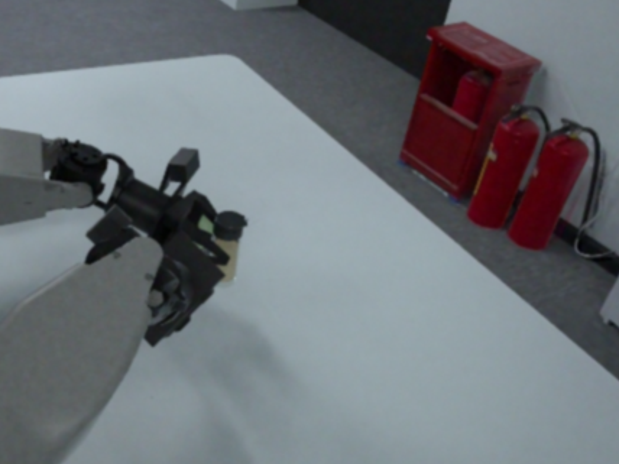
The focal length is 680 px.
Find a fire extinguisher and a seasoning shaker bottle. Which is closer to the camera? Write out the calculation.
Fire extinguisher: pixel (566, 153), depth ~ 229.6 cm
Seasoning shaker bottle: pixel (232, 245), depth ~ 84.4 cm
Depths: 84.4 < 229.6
Closer: seasoning shaker bottle
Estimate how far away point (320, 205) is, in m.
1.138
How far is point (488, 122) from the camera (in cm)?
249.7
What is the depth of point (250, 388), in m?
0.806
